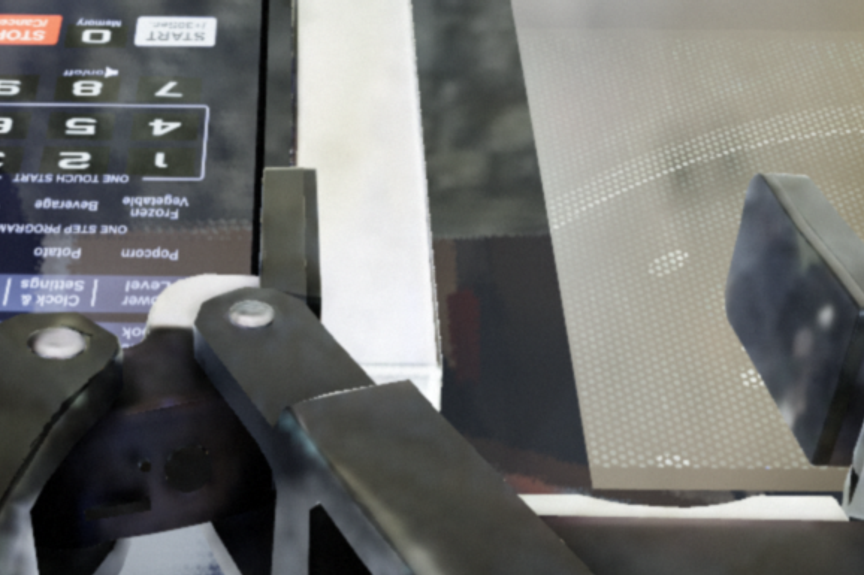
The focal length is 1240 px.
From the jaws, how far left or right is pixel (568, 429), in centimeters? Answer in JSON. Use signs: + is right. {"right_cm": 2.2}
Follow the gripper's pointing line: does it get within 1 cm of pixel (476, 64)? Answer in JSON. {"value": false}
Looking down the gripper's axis, how far ahead of the tips is pixel (476, 64), in centimeters? Answer in JSON. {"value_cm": 14.2}
To point my fingers straight at pixel (568, 429), up or down in my image? Answer in JSON. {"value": "down"}
Teleop check — nudging the hand 2 cm forward, would it still be short of pixel (568, 429)? Answer in JSON. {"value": true}
